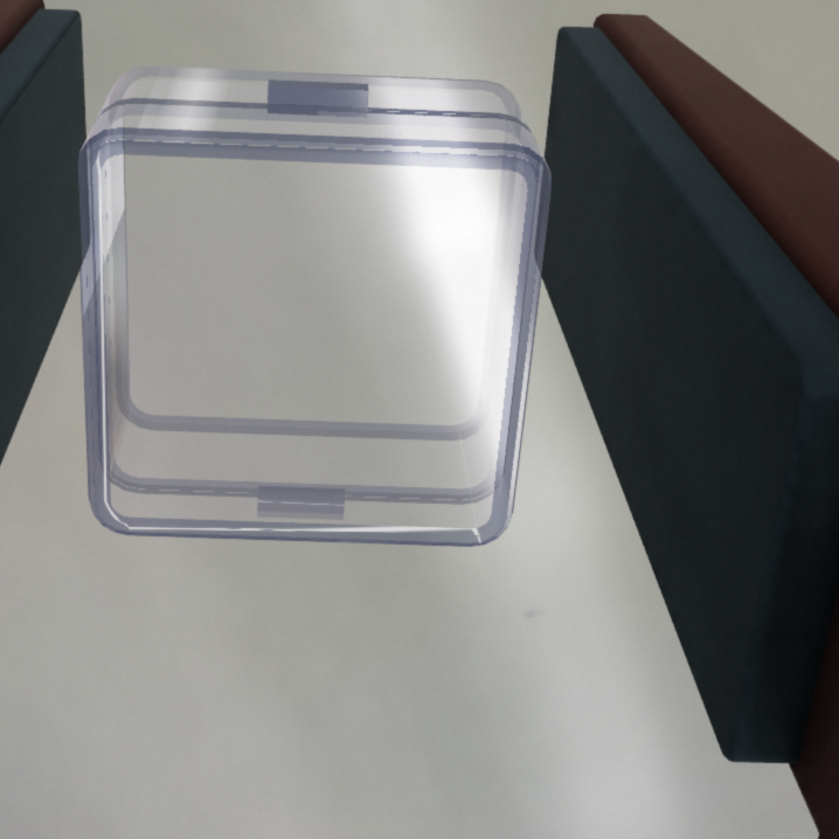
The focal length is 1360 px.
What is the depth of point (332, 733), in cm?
29.4
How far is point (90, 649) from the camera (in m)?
0.28
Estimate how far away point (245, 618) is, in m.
0.28
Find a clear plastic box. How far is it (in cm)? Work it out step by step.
Pixel: (382, 320)
Opposite edges: (302, 540), (318, 73)
Size in the image = sqrt((318 - 302)**2 + (540 - 73)**2) = 467 px
True size ~ 4.0 cm
Distance = focal length * true size / size in the image = 1360 * 4.0 / 467 = 11.6 cm
